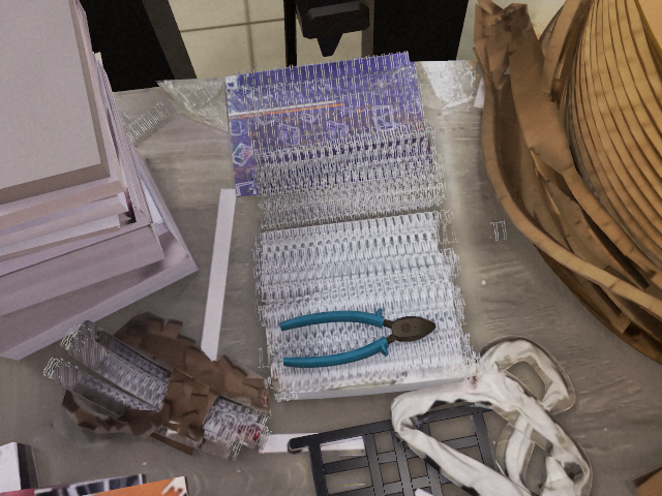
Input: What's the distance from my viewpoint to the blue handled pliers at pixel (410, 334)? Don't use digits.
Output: Eight hundred sixty millimetres
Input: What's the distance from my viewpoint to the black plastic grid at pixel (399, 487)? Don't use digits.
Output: Eight hundred sixty-seven millimetres
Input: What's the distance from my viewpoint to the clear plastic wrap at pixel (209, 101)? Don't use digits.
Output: Nine hundred eighty-seven millimetres
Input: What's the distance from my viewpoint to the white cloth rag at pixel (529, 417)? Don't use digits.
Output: Eight hundred seventy-two millimetres
